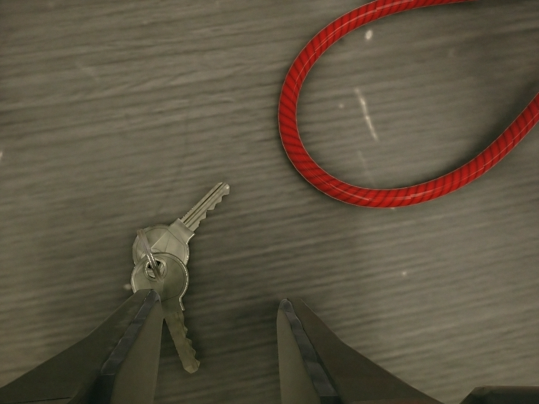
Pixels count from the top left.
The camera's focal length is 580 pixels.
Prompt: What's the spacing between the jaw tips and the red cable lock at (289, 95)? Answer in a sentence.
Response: Distance from the claw tips to the red cable lock at (289, 95) is estimated at 5.9 cm.

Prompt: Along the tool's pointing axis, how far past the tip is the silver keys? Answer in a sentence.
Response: The approach depth from the fingertips to the silver keys is about 1.2 cm.

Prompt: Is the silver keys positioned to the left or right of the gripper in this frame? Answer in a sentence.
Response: The silver keys is positioned to the gripper's left.

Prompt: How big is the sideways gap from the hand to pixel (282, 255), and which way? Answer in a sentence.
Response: To be in line with pixel (282, 255), the fingertips should slide 1.7 cm to the right.

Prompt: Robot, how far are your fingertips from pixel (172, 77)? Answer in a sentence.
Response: The straight-line distance between the gripper tips and pixel (172, 77) is 6.5 cm.

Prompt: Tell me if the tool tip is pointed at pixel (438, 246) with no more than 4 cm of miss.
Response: No

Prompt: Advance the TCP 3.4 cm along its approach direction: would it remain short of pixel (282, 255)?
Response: No

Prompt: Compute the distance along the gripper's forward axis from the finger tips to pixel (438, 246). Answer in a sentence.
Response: Projected onto the approach axis, the distance from the fingertips to pixel (438, 246) comes to 2.2 cm.

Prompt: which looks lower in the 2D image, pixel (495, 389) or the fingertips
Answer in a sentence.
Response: Pixel (495, 389) is lower in the 2D image.

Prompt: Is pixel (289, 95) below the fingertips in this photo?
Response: No.

